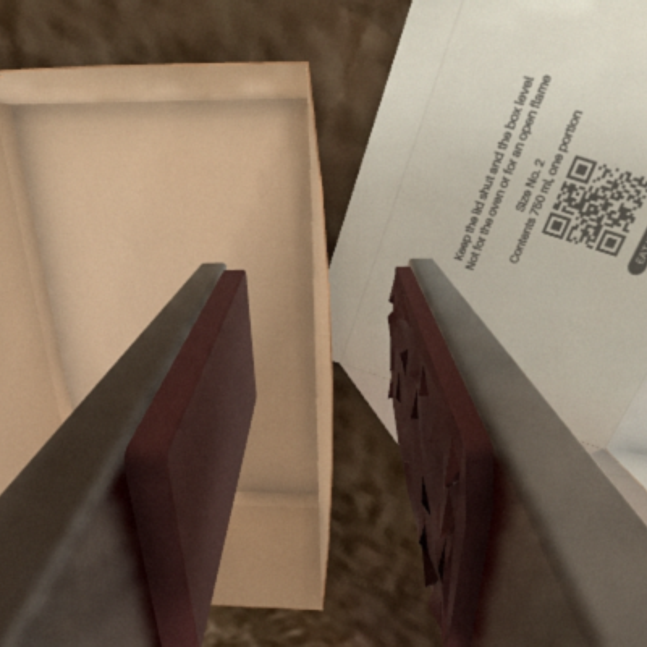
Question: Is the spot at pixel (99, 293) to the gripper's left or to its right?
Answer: Left

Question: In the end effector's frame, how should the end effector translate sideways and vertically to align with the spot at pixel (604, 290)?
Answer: Right 9.9 centimetres and down 3.3 centimetres

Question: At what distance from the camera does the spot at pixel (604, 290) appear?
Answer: Roughly 19.4 centimetres

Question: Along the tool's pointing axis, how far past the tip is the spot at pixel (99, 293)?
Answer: Roughly 12.2 centimetres

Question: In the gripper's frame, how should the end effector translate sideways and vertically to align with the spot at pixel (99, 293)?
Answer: Left 8.5 centimetres and down 3.9 centimetres

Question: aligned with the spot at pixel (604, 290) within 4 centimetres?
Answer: No

